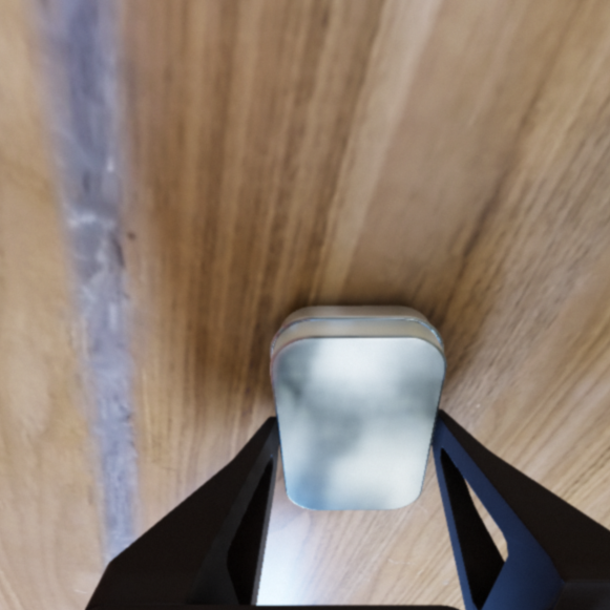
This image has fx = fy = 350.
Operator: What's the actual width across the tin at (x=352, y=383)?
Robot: 5.9 centimetres
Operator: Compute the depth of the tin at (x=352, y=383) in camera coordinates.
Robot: 12.3 centimetres
